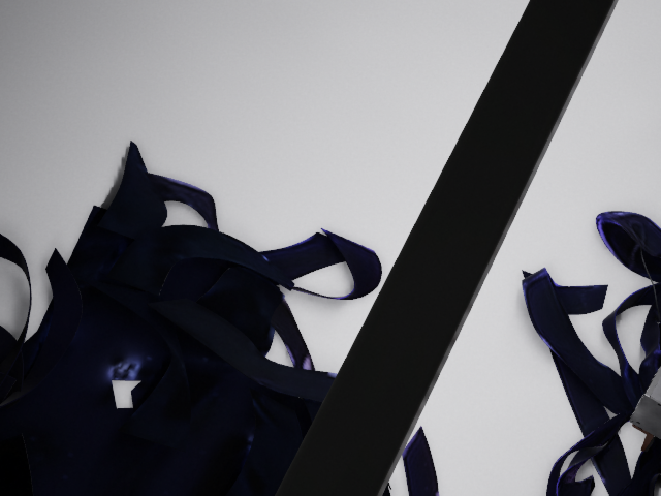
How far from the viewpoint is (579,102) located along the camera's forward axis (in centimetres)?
183.4

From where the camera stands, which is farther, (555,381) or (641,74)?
(641,74)

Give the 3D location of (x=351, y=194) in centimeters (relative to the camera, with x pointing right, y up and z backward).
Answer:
(2.8, 7.1, -176.6)

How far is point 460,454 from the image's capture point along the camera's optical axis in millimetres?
1605

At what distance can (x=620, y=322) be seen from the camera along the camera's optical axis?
1685 mm

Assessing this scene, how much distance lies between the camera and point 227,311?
164.6 cm

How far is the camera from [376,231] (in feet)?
5.711

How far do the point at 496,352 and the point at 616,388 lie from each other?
0.499 feet

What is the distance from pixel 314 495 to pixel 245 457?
3.025 feet

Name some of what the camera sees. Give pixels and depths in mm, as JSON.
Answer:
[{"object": "looped dark strap", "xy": [363, 261], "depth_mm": 1708}]

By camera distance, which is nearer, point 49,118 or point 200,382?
point 200,382

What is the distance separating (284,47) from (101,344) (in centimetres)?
50.6

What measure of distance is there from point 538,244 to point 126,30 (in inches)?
25.74

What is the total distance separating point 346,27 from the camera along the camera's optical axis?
1.888 metres

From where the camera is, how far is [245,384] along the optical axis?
1.639 m

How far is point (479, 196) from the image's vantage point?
0.769m

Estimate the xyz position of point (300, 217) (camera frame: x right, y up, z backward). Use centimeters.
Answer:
(-4.0, 4.0, -175.0)

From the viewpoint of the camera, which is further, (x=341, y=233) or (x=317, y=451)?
(x=341, y=233)
